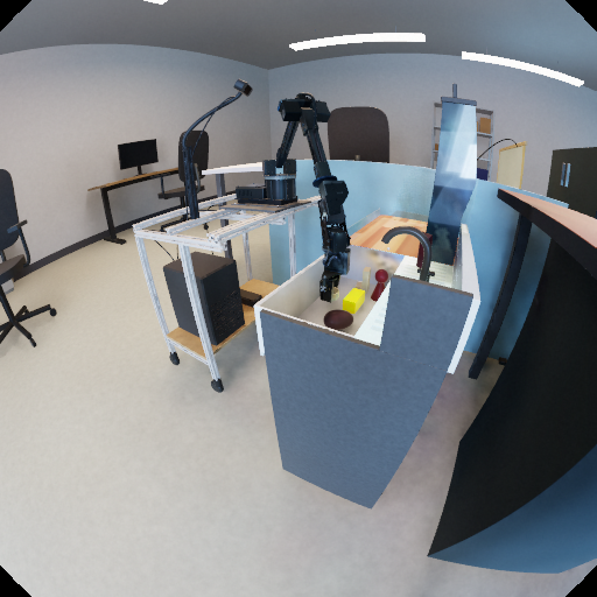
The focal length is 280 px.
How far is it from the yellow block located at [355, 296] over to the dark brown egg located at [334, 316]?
99 millimetres
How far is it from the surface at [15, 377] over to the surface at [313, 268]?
1644 millimetres
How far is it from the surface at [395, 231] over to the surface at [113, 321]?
1556 millimetres
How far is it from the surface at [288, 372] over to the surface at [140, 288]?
1659 millimetres
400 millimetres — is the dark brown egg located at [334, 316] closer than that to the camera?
nope
